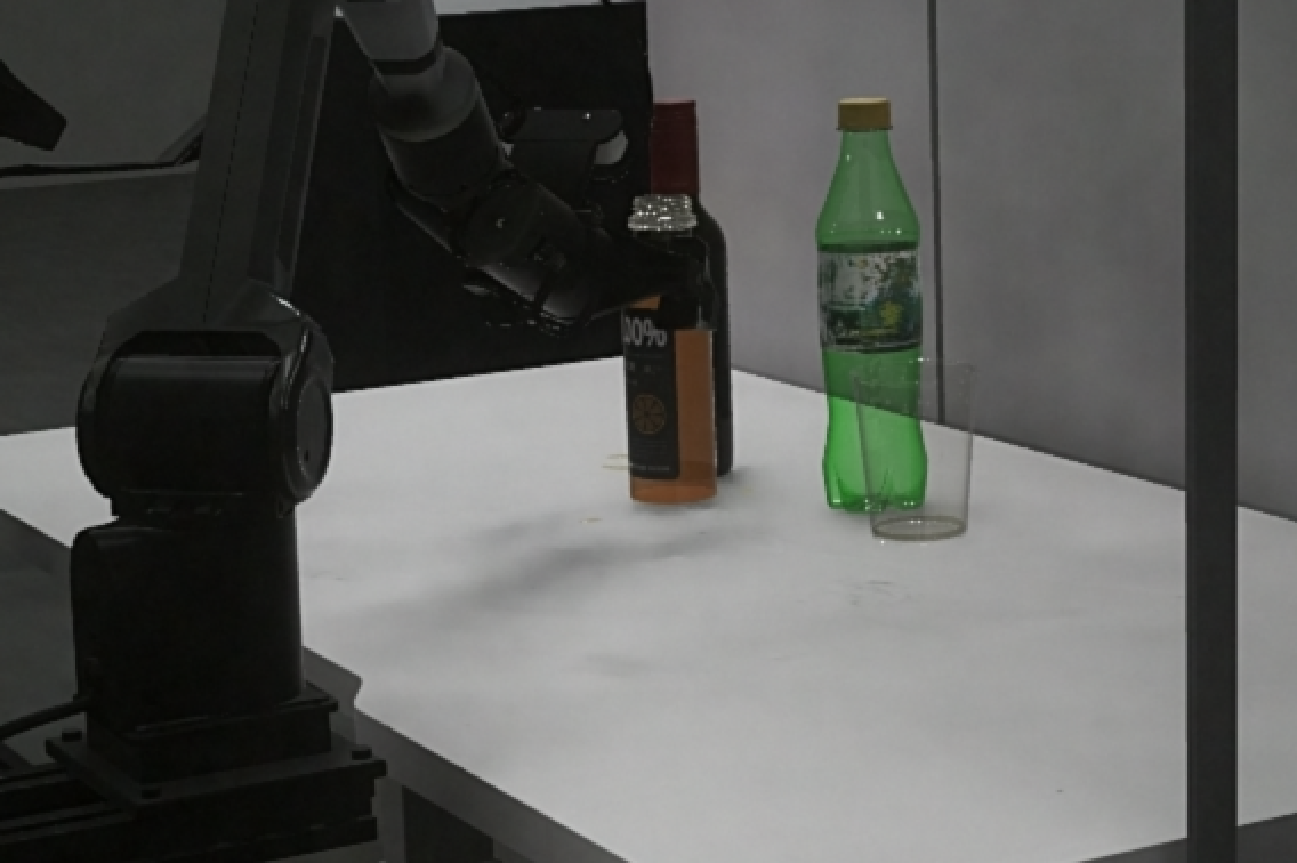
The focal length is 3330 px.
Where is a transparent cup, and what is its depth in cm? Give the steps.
Position in the image: (928, 489)
Opposite edges: (861, 452), (972, 452)
Apparent size = 972 - 861 = 111 px
Real size ≈ 6.3 cm
Depth = focal length × real size / apparent size = 3330 × 6.3 / 111 = 189.0 cm
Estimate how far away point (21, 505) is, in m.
2.09
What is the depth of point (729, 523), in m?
1.96
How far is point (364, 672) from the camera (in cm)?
165.5
